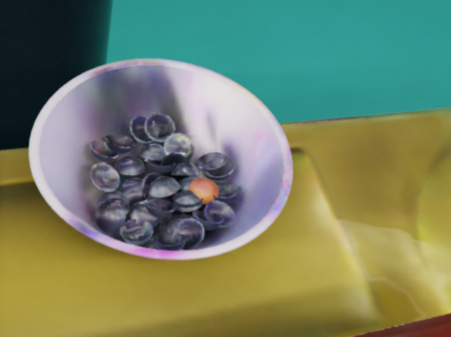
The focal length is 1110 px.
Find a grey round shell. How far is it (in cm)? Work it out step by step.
Position in the image: (132, 236)
Edges: (119, 228), (151, 235)
Span in the image = √((151 − 119)² + (235 − 228)²) = 33 px
Real span ≈ 1.6 cm
Distance = focal length × real span ÷ span in the image = 1110 × 1.6 ÷ 33 = 53.8 cm
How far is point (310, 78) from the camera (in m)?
1.776
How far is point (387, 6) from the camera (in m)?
1.939
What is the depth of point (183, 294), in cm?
54.1
